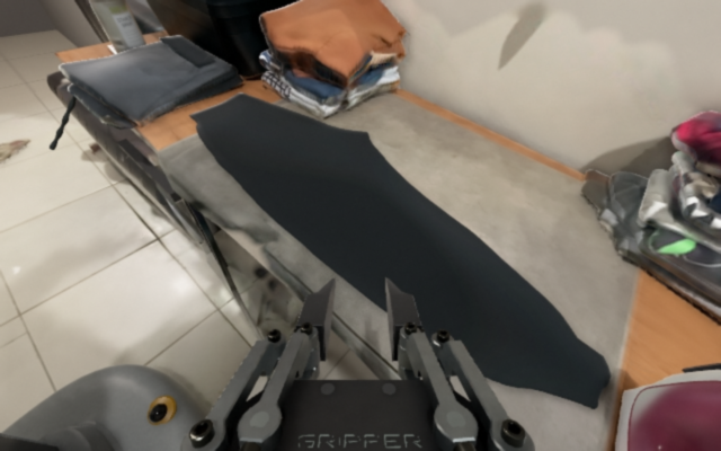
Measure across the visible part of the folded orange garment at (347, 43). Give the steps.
True size: about 24.5 cm
Endpoints: (267, 43), (403, 43)
Size in the image = 403 - 267 = 136 px
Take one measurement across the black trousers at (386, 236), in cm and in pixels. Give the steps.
True size: about 62.6 cm
Endpoints: (233, 95), (559, 396)
Size in the image = sqrt((559 - 233)^2 + (396 - 95)^2) = 444 px
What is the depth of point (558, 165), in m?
0.476
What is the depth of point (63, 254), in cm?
127.6
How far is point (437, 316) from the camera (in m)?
0.288
